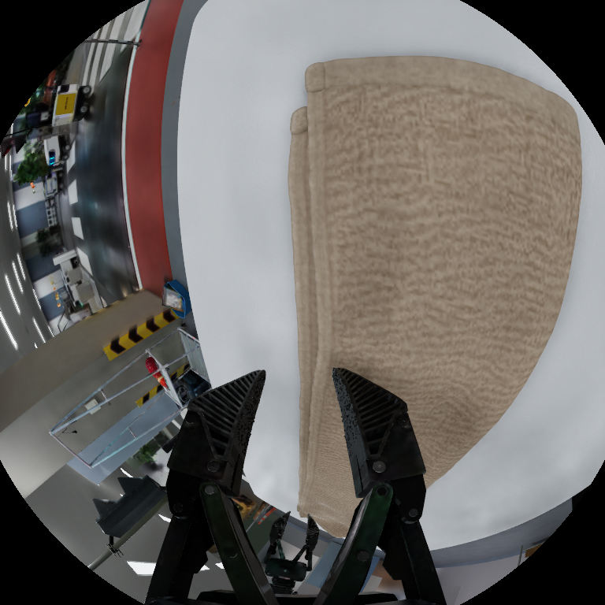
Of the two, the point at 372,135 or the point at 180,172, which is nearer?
the point at 372,135

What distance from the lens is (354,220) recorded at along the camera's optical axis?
11.4cm

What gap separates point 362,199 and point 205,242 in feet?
0.47

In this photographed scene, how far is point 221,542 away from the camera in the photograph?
0.04m

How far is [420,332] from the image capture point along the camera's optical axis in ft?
0.41

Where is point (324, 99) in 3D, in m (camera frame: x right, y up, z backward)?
(0.012, 0.107, -0.091)

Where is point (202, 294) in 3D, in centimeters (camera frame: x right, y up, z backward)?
(-10.2, 0.8, -22.5)

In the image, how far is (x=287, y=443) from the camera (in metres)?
0.28

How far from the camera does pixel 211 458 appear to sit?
0.239ft

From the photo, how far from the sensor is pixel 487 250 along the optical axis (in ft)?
0.28

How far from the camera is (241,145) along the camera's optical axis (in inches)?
5.30

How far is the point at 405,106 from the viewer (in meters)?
0.08

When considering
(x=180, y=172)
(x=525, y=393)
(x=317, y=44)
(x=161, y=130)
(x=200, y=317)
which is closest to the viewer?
(x=317, y=44)

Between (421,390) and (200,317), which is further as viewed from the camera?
(200,317)

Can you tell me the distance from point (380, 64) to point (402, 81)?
0.01 m

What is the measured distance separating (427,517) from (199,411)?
41.1 centimetres

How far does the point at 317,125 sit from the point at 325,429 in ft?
0.80
